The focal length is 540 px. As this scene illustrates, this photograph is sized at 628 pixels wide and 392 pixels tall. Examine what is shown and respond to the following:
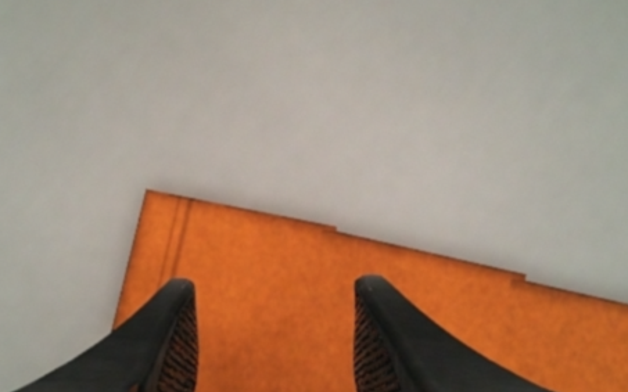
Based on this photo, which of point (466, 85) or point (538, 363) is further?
point (466, 85)

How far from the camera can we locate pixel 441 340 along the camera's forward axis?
0.293 feet

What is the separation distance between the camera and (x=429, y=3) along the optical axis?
0.229m

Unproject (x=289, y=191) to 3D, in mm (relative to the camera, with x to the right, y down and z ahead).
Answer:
(-10, -2, 215)

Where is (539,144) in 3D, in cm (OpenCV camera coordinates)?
(8.8, -2.0, 21.7)

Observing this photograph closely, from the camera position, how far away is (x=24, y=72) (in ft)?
0.743

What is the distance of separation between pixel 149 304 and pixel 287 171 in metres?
0.121

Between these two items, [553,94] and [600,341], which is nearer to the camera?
[600,341]

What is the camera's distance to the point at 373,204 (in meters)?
0.214

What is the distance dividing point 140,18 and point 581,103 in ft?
0.599

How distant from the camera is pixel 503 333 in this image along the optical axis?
19.9cm

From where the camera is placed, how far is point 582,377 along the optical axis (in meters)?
0.196

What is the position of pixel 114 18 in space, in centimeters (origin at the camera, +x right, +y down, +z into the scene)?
(-8.5, -7.5, 23.0)

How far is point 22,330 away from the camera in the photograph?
207 millimetres

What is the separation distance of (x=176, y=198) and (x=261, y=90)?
0.056m

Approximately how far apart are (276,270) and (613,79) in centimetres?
15.2

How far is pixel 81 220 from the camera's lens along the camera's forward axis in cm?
21.5

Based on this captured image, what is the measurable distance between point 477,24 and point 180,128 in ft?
0.419

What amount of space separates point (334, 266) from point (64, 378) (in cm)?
13.9

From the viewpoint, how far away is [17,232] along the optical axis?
8.44 inches
